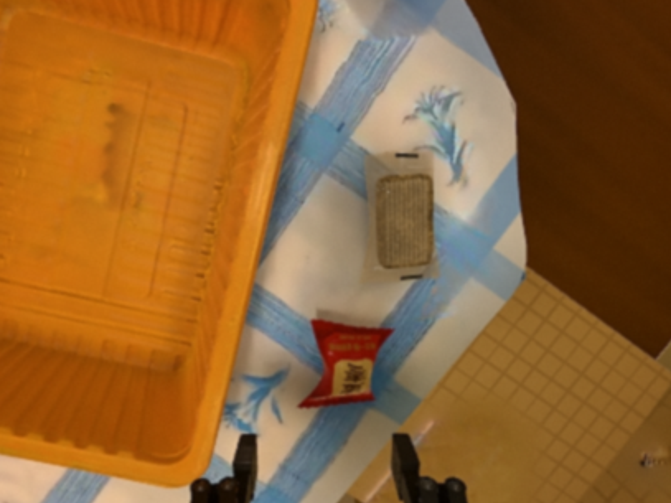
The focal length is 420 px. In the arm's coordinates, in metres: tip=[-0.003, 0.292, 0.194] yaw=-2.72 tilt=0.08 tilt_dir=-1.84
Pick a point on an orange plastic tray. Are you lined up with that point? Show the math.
Orange plastic tray: pixel (46, 244)
Where the gripper would land: (310, 350)
Gap right in the picture ~ -0.167 m
Gap up in the picture ~ 0.076 m
Picture right, in the arm's axes = (cos(yaw), sin(yaw)) = (cos(-2.72), sin(-2.72)) = (-0.912, -0.409)
Picture up, in the arm's axes = (-sin(yaw), cos(yaw)) = (0.409, -0.912)
Move = gap right * picture right + gap up * picture up = -0.167 * (-0.912, -0.409) + 0.076 * (0.409, -0.912) = (0.183, -0.001) m
New position = tip + move = (-0.003, 0.292) + (0.183, -0.001) = (0.180, 0.291) m
Distance to move = sqrt(0.183**2 + (-0.001)**2) = 0.183 m
Lined up (within 0.02 m)? 0.183 >= 0.02, so no
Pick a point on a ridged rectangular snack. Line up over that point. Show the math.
Ridged rectangular snack: pixel (391, 216)
Where the gripper would land: (310, 350)
Gap right in the picture ~ 0.050 m
Gap up in the picture ~ 0.093 m
Picture right, in the arm's axes = (cos(yaw), sin(yaw)) = (cos(-2.72), sin(-2.72)) = (-0.912, -0.409)
Picture up, in the arm's axes = (-sin(yaw), cos(yaw)) = (0.409, -0.912)
Move = gap right * picture right + gap up * picture up = 0.050 * (-0.912, -0.409) + 0.093 * (0.409, -0.912) = (-0.008, -0.105) m
New position = tip + move = (-0.003, 0.292) + (-0.008, -0.105) = (-0.011, 0.187) m
Distance to move = sqrt((-0.008)**2 + (-0.105)**2) = 0.105 m
Already lined up (within 0.02 m)? 0.105 >= 0.02, so no
